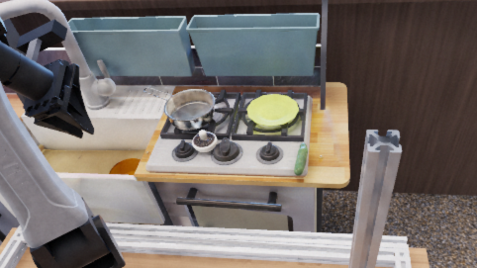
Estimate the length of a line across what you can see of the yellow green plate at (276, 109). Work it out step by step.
Physical span ≈ 9.6 cm
Edge pixels: (247, 113), (297, 106)
Span in pixels = sqrt((297 - 247)^2 + (113 - 106)^2) = 50 px
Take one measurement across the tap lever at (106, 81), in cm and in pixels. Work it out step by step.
Physical span ≈ 6.0 cm
Edge pixels: (106, 67), (106, 95)
Span in pixels = 95 - 67 = 28 px
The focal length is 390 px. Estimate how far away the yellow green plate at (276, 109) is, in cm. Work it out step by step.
Depth = focal length * physical span / span in pixels = 390 * 9.6 / 50 = 74.9 cm
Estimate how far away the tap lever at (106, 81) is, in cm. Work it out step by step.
Depth = focal length * physical span / span in pixels = 390 * 6.0 / 28 = 83.6 cm
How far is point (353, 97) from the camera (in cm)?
103.3
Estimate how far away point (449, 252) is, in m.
1.131
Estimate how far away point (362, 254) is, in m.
0.331
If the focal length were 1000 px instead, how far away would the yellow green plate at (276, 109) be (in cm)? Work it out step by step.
Depth = focal length * physical span / span in pixels = 1000 * 9.6 / 50 = 192.0 cm
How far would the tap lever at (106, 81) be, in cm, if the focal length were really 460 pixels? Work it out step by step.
Depth = focal length * physical span / span in pixels = 460 * 6.0 / 28 = 98.6 cm
